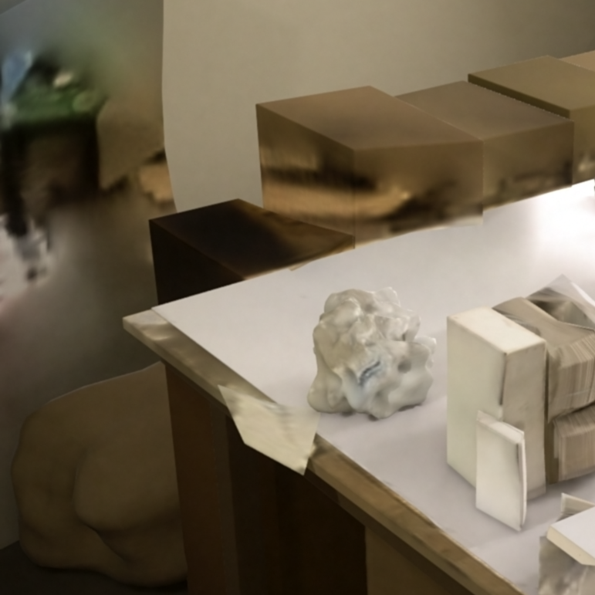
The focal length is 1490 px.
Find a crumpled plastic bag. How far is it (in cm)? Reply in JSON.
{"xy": [363, 329], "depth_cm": 218.9}
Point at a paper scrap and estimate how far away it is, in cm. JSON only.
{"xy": [289, 443], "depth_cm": 218.2}
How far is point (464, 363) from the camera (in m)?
2.01
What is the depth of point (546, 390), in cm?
199.1
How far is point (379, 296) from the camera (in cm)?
228.9
